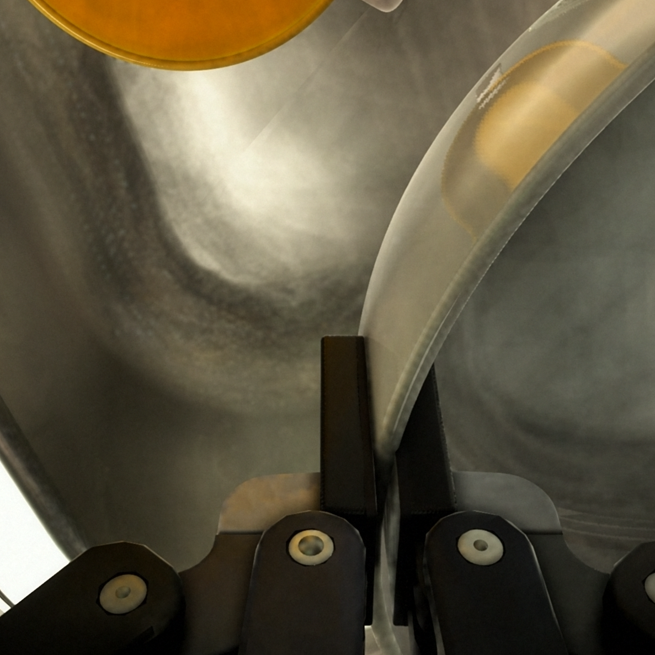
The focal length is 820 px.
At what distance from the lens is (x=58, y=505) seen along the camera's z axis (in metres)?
0.23

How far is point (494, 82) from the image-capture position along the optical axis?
0.373 ft

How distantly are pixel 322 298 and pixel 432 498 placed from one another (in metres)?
0.28

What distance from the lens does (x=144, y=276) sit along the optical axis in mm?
349

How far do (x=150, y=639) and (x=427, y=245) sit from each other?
0.186 feet

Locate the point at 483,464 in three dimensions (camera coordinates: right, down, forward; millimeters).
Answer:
(36, 32, 189)

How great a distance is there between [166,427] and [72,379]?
58mm

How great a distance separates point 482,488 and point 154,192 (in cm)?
26.2

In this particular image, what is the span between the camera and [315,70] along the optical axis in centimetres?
32.4

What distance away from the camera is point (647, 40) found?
83 millimetres

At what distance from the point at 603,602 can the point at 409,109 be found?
0.28m

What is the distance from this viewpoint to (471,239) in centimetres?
9.2

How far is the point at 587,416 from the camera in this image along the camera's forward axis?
190 mm

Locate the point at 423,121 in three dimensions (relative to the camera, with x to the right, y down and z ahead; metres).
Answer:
(0.041, -0.088, 0.346)

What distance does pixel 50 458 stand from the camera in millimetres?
229

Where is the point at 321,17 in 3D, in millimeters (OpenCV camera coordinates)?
(-2, -119, 313)

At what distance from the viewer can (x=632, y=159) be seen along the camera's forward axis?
0.505 ft

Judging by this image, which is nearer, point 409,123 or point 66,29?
point 66,29

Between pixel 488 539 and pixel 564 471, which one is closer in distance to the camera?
pixel 488 539

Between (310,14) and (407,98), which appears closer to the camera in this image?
(310,14)

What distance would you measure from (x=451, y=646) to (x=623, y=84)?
58 millimetres

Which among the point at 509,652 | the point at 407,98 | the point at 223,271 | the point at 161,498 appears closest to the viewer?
the point at 509,652

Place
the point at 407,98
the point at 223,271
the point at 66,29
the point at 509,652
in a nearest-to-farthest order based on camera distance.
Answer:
the point at 509,652, the point at 66,29, the point at 407,98, the point at 223,271
